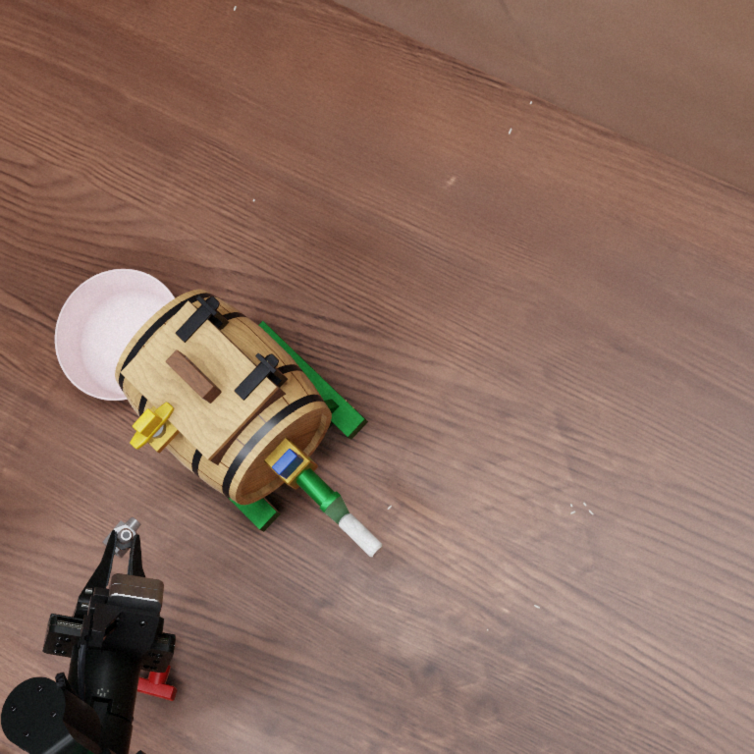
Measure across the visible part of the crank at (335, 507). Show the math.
Physical size ≈ 9.7 cm
Endpoints: (301, 473), (379, 551)
Apparent size = √((379 - 301)² + (551 - 473)²) = 110 px
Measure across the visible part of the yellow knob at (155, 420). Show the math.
Physical size ≈ 4.7 cm
Endpoints: (131, 445), (171, 405)
Apparent size = √((171 - 131)² + (445 - 405)²) = 57 px
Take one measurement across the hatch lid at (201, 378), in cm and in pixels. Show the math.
Physical size ≈ 10.9 cm
Endpoints: (155, 334), (246, 422)
Apparent size = √((246 - 155)² + (422 - 334)²) = 127 px
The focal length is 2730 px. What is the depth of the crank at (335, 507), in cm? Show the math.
Distance from the camera = focal length · physical size / apparent size = 2730 · 9.7 / 110 = 240.7 cm
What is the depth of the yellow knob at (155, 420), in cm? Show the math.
Distance from the camera = focal length · physical size / apparent size = 2730 · 4.7 / 57 = 225.1 cm
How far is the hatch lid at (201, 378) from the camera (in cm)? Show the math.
Distance from the camera = focal length · physical size / apparent size = 2730 · 10.9 / 127 = 234.3 cm
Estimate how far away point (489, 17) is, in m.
2.225
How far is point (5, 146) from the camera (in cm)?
253.5
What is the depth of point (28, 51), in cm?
254.9
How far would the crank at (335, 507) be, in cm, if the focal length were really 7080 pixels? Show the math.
Distance from the camera = focal length · physical size / apparent size = 7080 · 9.7 / 110 = 624.3 cm
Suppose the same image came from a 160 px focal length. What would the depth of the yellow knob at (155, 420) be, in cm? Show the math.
Distance from the camera = focal length · physical size / apparent size = 160 · 4.7 / 57 = 13.2 cm
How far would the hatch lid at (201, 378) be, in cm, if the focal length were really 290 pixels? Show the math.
Distance from the camera = focal length · physical size / apparent size = 290 · 10.9 / 127 = 24.9 cm
